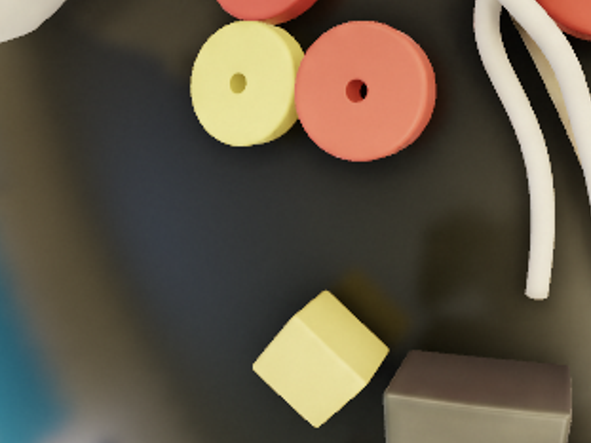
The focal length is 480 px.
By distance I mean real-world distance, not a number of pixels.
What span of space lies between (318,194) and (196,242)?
5.3cm

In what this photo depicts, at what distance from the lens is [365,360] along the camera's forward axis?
0.435ft

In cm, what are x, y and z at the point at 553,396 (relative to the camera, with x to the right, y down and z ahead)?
(6.4, 4.4, 10.3)

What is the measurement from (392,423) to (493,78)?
9.3 cm

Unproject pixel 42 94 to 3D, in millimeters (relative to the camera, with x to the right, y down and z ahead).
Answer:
(-120, -60, 202)

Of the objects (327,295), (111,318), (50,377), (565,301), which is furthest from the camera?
(50,377)

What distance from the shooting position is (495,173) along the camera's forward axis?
0.12 m

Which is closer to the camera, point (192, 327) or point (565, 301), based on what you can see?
point (565, 301)

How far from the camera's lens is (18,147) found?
22.1cm

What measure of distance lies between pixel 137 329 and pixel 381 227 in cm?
12.4

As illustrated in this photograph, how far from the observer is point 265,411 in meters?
0.18

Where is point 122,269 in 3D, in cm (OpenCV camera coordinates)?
(-7.4, 1.9, 19.7)

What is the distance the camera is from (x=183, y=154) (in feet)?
0.55

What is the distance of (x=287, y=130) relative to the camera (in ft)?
0.47

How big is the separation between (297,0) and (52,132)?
139 mm

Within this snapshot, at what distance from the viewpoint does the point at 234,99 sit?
5.42 inches

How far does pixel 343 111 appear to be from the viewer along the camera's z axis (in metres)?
0.12

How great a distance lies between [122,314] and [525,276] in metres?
0.17

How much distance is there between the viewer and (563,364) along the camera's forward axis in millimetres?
118

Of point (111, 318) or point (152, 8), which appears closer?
point (152, 8)

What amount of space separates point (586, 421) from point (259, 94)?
13.7 cm

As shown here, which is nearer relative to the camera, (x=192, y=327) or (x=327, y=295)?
(x=327, y=295)

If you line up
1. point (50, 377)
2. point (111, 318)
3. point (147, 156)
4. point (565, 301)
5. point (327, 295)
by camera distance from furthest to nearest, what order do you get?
point (50, 377) → point (111, 318) → point (147, 156) → point (327, 295) → point (565, 301)
